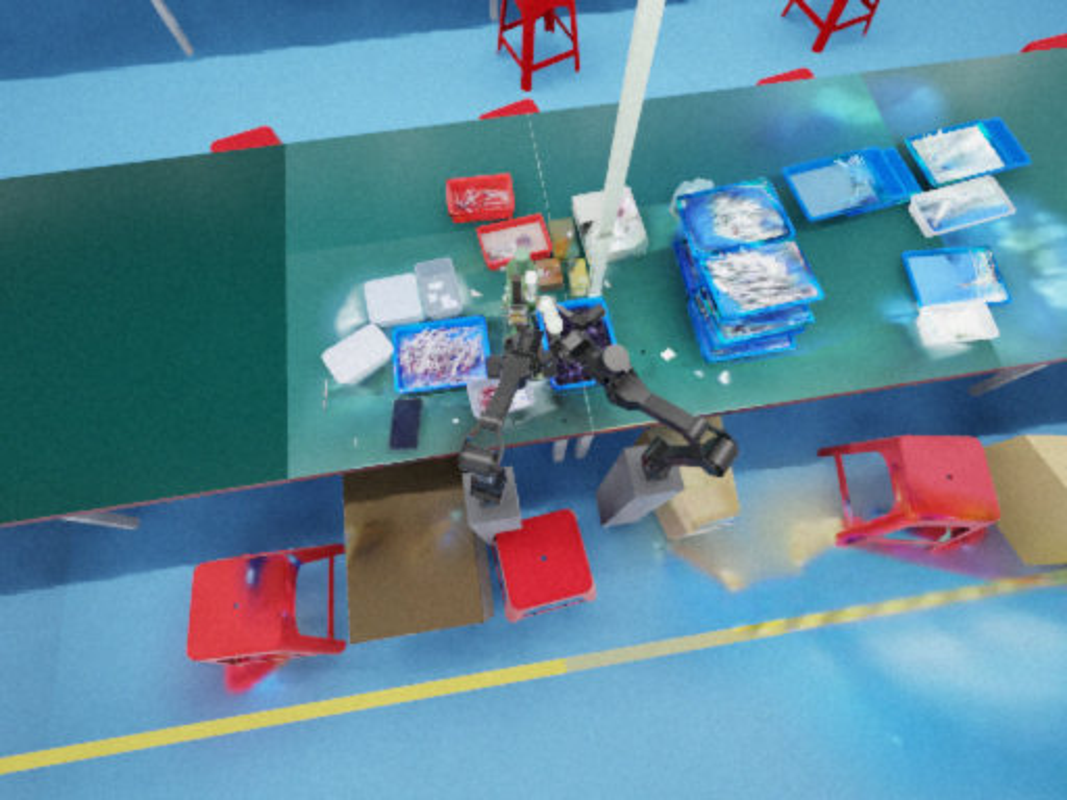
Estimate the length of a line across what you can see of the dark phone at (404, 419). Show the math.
Real size ~ 15.0 cm
Edge pixels: (402, 449), (407, 398)
Size in pixels = sqrt((407 - 402)**2 + (449 - 398)**2) = 51 px
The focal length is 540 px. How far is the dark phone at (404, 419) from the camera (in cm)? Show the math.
Depth = focal length * real size / size in pixels = 540 * 15.0 / 51 = 158.8 cm
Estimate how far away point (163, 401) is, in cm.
155.5
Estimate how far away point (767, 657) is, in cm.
203.0
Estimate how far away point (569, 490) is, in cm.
223.9
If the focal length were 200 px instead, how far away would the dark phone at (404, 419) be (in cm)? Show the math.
Depth = focal length * real size / size in pixels = 200 * 15.0 / 51 = 58.8 cm
